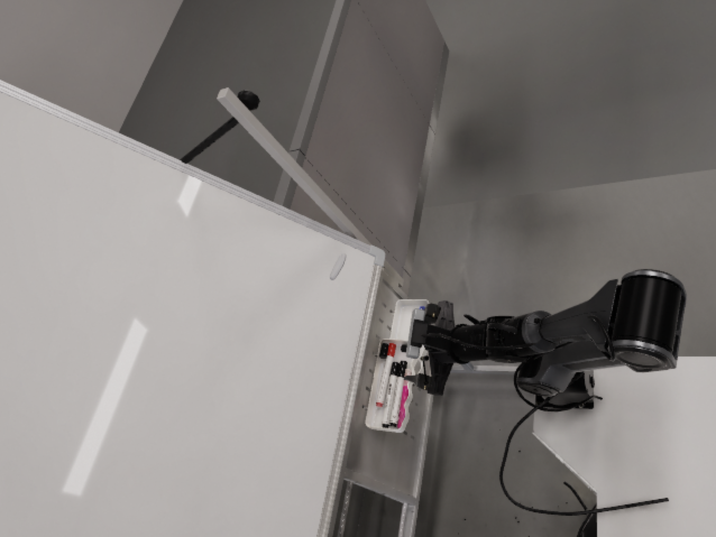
### Depth reading at the white marker at (391, 394)?
1: 60.1cm
2: 119.9cm
2

### Say the depth of the white tray at (374, 413).
1: 120.8cm
2: 38.1cm
3: 215.0cm
4: 67.9cm
1

### Camera-to-point (91, 345) range?
1: 44.3cm
2: 176.5cm
3: 88.4cm
3

### Could you estimate how far point (228, 462) is from the camera?
1: 93.0cm
2: 47.8cm
1

### Camera distance of point (425, 475)?
1: 367.8cm
2: 175.6cm
3: 1613.7cm
4: 770.4cm
2

### Estimate depth: point (278, 434).
1: 98.5cm
2: 164.7cm
1

### Do you think point (294, 415) or point (376, 77) is closer to the camera?
1: point (294, 415)
2: point (376, 77)
1

### how far away is the white tray at (374, 413) from the white marker at (391, 394)
1: 20.6cm
2: 8.7cm
3: 13.4cm
4: 5.6cm
4

